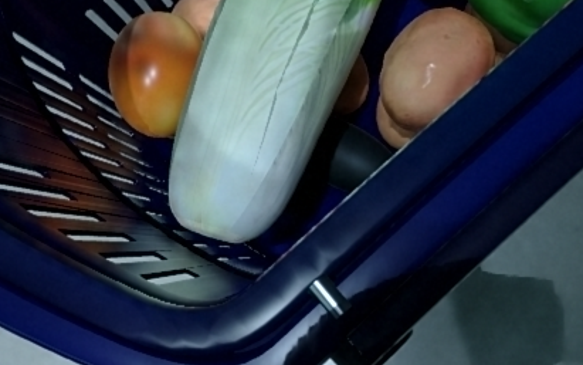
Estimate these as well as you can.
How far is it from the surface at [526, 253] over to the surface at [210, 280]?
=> In the real scene, the surface at [526, 253] and the surface at [210, 280] are separated by 32.0 cm, point to point.
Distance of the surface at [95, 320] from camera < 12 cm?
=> no
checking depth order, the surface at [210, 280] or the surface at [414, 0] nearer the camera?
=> In the comparison between the surface at [210, 280] and the surface at [414, 0], the closer to the camera is the surface at [210, 280].
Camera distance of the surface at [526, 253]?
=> From where the picture was taken, the surface at [526, 253] is about 51.1 cm away.
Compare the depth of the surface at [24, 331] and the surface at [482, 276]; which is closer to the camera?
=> Of the surface at [24, 331] and the surface at [482, 276], the lower depth value goes to the surface at [24, 331].
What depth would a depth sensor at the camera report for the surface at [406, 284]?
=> The surface at [406, 284] is at a depth of 16.8 cm.
